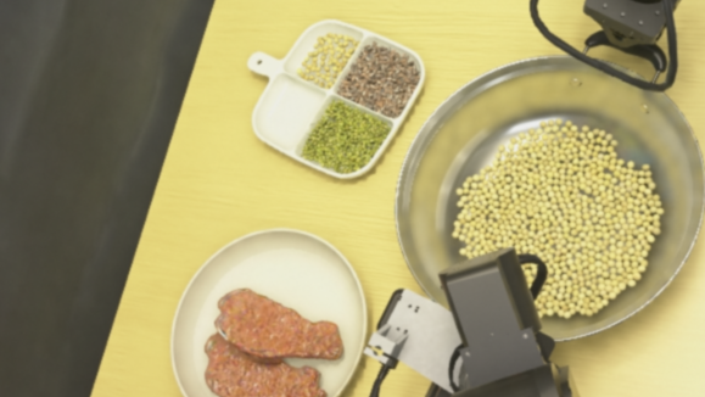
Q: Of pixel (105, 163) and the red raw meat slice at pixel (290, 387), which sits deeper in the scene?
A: pixel (105, 163)
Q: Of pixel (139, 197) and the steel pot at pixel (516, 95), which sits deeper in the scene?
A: pixel (139, 197)
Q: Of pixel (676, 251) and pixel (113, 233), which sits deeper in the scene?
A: pixel (113, 233)
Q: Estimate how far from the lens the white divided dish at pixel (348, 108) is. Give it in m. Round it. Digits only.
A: 1.12
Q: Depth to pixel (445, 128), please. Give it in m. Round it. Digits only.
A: 1.02
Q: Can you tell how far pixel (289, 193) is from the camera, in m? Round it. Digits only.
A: 1.12
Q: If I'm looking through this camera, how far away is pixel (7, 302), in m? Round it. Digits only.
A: 1.08
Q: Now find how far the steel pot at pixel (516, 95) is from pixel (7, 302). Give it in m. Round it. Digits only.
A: 0.56
